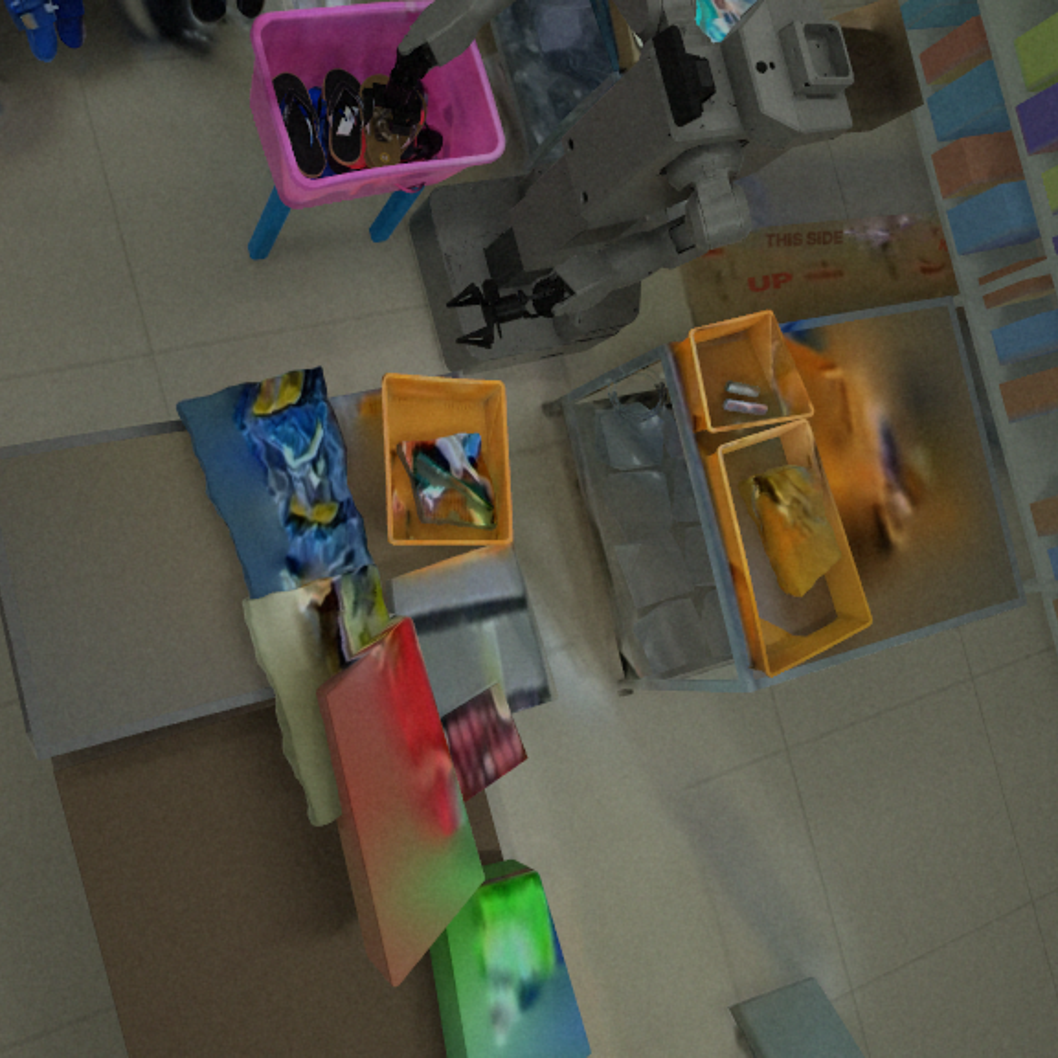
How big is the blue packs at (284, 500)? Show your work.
Actual span ≈ 42.8 cm
Opposite edges: (247, 382), (310, 580)
Apparent span = √((310 - 247)² + (580 - 382)²) = 208 px
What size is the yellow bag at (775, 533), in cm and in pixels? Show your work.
Actual span ≈ 55.5 cm
Opposite edges: (745, 437), (814, 655)
Apparent span = √((814 - 745)² + (655 - 437)²) = 229 px
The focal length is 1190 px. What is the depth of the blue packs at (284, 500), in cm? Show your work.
Depth = focal length × actual span / apparent span = 1190 × 42.8 / 208 = 244.9 cm
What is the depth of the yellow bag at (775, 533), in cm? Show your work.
Depth = focal length × actual span / apparent span = 1190 × 55.5 / 229 = 288.4 cm
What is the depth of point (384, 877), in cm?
232.5
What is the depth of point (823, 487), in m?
2.935
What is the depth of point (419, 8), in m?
2.801
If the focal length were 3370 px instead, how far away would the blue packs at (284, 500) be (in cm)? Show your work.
Depth = focal length × actual span / apparent span = 3370 × 42.8 / 208 = 693.4 cm
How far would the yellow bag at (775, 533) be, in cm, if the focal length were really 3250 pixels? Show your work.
Depth = focal length × actual span / apparent span = 3250 × 55.5 / 229 = 787.7 cm
